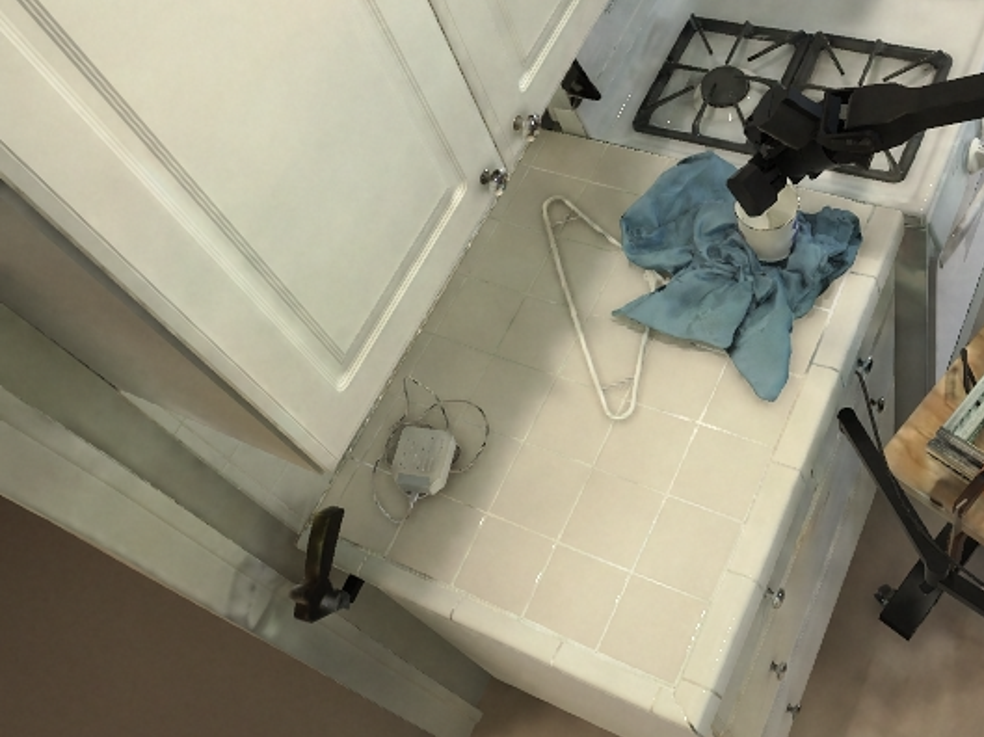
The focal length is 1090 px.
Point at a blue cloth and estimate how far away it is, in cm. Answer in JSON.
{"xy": [689, 222], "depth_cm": 163.5}
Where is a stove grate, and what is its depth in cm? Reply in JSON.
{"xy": [912, 53], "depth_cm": 173.5}
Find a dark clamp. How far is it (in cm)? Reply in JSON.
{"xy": [322, 592], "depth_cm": 143.8}
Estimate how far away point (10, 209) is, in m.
0.68
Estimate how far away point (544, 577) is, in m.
1.42
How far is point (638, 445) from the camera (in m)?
1.49
